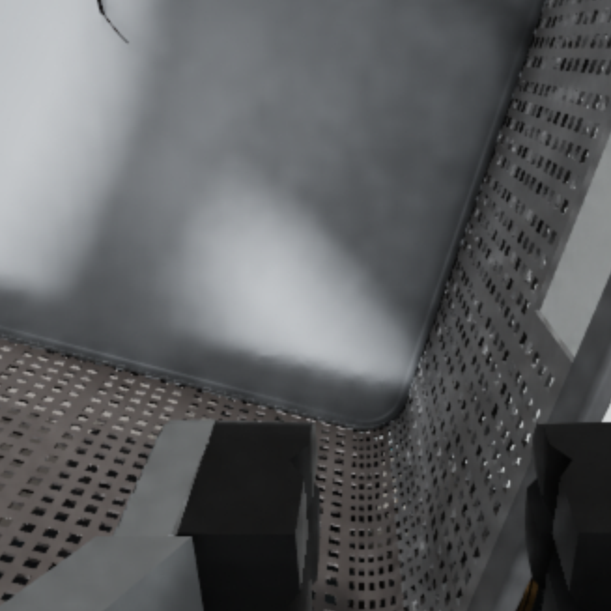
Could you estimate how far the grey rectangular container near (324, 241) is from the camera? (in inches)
~9.8 inches
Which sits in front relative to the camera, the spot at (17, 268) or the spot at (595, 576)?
The spot at (595, 576)
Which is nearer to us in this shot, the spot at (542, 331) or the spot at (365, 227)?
The spot at (542, 331)
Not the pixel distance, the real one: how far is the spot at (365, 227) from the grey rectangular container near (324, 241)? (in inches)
~0.6 inches
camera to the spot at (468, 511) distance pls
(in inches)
~6.8 inches
